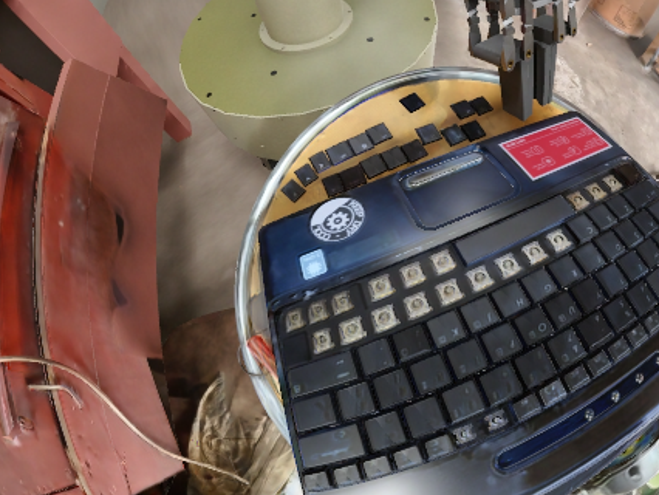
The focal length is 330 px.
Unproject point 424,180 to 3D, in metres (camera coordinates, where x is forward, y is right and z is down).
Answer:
(0.210, 0.063, -0.045)

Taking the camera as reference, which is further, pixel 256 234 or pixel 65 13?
pixel 65 13

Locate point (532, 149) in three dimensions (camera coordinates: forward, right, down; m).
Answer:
(0.195, 0.143, -0.069)

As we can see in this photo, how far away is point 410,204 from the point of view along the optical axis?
8.05 inches

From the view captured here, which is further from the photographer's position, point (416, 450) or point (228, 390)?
point (228, 390)

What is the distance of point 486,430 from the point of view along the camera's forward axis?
11.9 cm

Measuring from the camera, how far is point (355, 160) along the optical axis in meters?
0.255

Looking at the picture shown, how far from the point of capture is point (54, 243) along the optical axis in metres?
0.300

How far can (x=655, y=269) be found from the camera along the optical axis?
0.117 metres

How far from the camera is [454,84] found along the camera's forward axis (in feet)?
0.847

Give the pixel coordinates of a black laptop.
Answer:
[454,393]

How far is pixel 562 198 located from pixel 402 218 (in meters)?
0.103

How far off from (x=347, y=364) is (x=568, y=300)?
115 mm

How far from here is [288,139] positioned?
577mm

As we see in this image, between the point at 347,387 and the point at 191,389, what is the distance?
0.613m

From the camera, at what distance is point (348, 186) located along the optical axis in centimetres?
24.8

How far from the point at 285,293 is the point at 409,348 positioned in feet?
0.263

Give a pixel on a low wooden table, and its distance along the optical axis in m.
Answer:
[658,54], 0.639 m

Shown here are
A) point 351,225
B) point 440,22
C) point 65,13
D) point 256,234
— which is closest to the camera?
point 351,225
